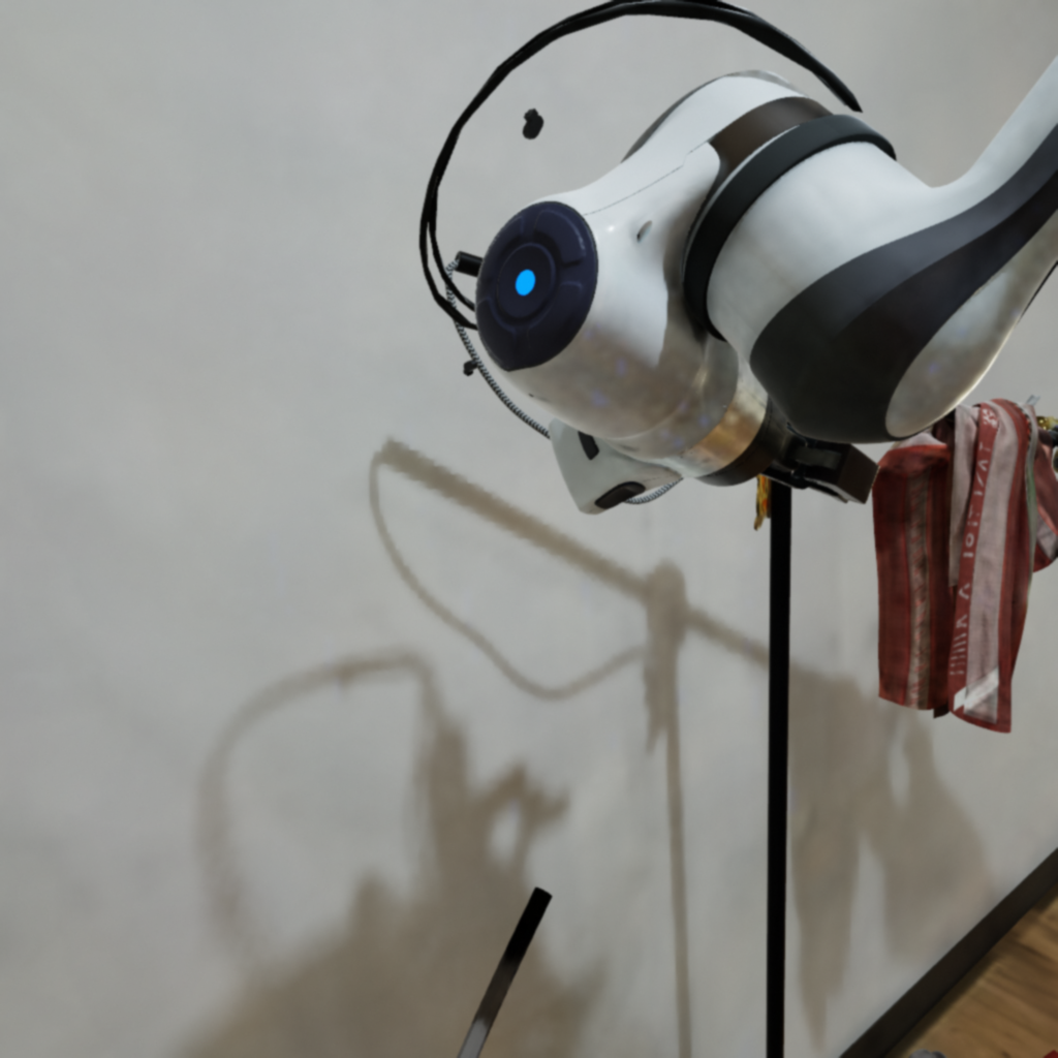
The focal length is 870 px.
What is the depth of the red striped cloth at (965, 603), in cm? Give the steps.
Actual size ≈ 31.6 cm
Edges: (965, 405), (965, 720)
Size in pixels = 720 − 405 = 315 px
Depth = focal length × actual size / size in pixels = 870 × 31.6 / 315 = 87.3 cm
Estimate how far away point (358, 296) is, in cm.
73.4
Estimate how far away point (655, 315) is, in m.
0.365
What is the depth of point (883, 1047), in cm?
146.8
